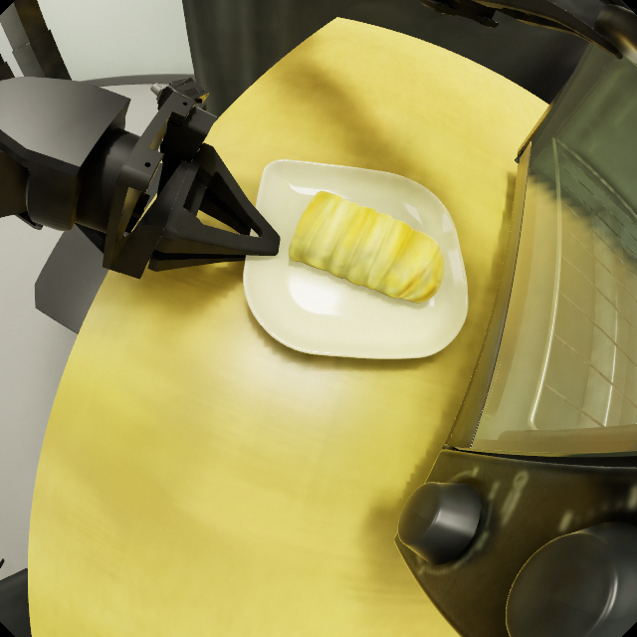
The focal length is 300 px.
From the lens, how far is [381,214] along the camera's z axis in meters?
0.181

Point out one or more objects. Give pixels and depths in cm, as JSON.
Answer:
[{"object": "yellow bread", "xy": [417, 260], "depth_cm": 17.0}]

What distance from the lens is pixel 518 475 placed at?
0.079 meters

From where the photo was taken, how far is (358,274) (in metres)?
0.178

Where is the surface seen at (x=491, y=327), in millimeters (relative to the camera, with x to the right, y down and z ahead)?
(104, 6, 162)

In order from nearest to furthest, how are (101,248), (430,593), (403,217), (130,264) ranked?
(430,593)
(130,264)
(403,217)
(101,248)

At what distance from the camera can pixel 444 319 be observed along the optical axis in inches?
7.33

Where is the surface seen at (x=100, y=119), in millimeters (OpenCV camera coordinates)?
(-100, -91, 92)

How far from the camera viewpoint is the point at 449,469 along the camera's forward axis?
0.122 metres

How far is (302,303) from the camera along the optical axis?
0.607 feet

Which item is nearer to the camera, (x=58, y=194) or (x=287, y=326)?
(x=58, y=194)

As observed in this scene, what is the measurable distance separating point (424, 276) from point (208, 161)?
142 mm

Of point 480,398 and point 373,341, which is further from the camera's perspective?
point 373,341

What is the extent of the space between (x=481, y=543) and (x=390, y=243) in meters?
0.156

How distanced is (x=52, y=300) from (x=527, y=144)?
3.591 feet

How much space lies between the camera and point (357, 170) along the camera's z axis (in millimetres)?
210

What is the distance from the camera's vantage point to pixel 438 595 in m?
0.070

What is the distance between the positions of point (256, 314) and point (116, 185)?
10.0cm
